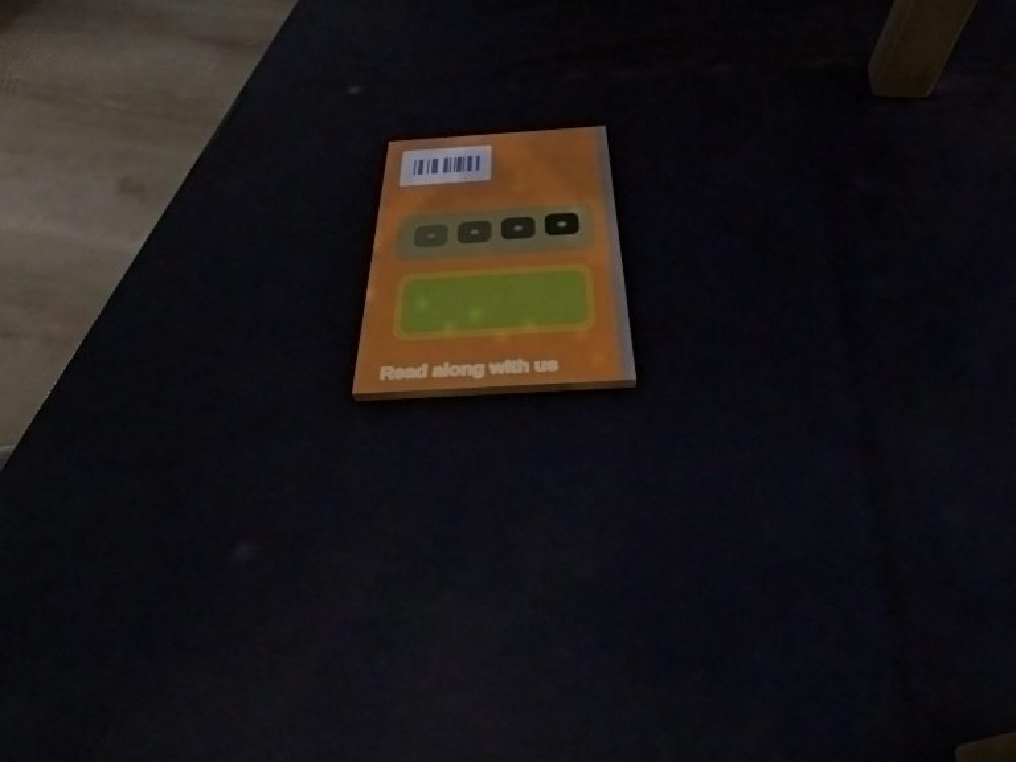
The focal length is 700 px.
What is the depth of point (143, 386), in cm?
36.9
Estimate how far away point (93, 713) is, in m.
0.28
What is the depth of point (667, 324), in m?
0.36
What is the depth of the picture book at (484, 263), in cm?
39.0
